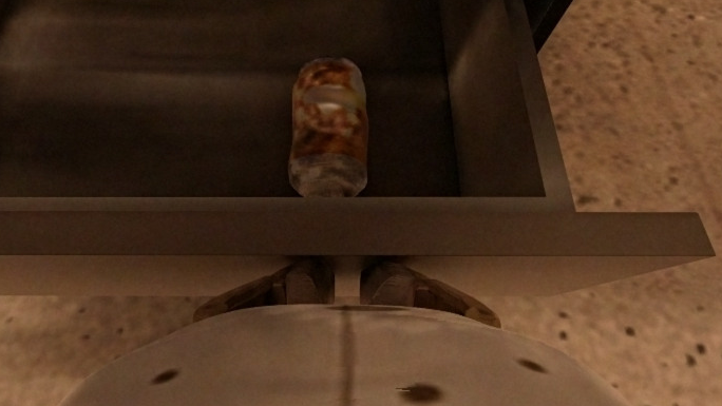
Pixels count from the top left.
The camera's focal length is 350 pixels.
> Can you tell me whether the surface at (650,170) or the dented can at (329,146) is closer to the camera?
The dented can at (329,146)
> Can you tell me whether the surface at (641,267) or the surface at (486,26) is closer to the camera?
The surface at (641,267)
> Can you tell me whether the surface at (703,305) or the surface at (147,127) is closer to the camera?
The surface at (147,127)
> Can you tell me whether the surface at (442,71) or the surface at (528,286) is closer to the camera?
The surface at (528,286)
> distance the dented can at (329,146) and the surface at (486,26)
142 millimetres
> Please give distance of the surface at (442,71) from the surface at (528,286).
230 millimetres
